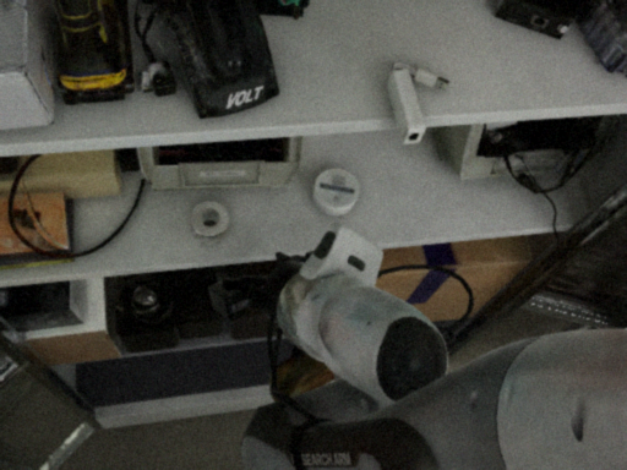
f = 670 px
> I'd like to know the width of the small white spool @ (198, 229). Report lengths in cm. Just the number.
4.8
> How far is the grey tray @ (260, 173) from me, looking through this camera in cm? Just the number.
90.4
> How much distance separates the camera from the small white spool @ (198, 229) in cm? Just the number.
89.4
